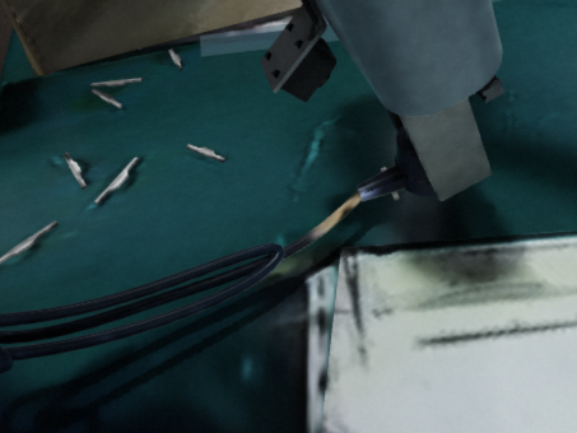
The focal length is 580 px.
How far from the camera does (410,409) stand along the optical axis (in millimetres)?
254

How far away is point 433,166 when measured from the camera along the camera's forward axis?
0.279 m

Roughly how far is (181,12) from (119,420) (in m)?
0.358

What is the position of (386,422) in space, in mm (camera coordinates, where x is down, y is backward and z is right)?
(89, -253, 43)

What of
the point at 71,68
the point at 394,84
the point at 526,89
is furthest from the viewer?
the point at 71,68

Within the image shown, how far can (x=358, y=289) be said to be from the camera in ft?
0.991

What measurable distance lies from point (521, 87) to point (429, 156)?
0.538 feet

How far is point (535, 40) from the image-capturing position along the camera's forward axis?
429mm

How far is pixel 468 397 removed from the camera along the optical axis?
25.2 cm

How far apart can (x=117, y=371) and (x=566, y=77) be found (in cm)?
34.1

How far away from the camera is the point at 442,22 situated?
16.7cm

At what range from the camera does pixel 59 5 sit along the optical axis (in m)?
0.502

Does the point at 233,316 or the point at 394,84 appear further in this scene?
the point at 233,316

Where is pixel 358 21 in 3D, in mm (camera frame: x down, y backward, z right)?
(-57, -168, 21)

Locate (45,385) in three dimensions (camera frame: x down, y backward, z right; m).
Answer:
(0.087, -0.305, -0.125)

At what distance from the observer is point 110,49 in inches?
20.96

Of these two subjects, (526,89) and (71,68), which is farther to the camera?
(71,68)

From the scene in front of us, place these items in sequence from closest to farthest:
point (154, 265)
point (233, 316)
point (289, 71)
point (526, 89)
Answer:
point (289, 71) → point (233, 316) → point (154, 265) → point (526, 89)

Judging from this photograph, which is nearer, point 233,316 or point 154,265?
point 233,316

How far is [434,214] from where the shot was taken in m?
0.330

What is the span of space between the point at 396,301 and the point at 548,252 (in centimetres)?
8.1

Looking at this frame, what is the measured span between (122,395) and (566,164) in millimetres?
275

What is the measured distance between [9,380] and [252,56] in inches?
12.30
